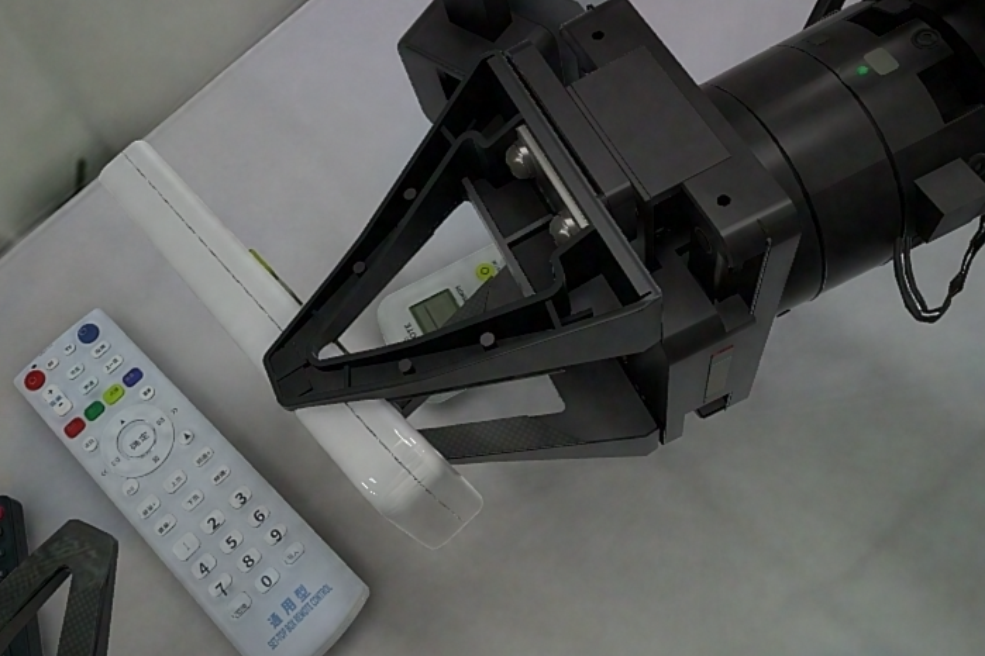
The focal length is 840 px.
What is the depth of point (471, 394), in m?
0.356
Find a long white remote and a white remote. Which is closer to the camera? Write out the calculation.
Long white remote: at (181, 469), depth ≈ 33.7 cm
White remote: at (210, 256), depth ≈ 20.3 cm
Depths: 20.3 < 33.7
Answer: white remote
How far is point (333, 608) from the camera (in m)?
0.306
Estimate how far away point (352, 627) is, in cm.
32.4
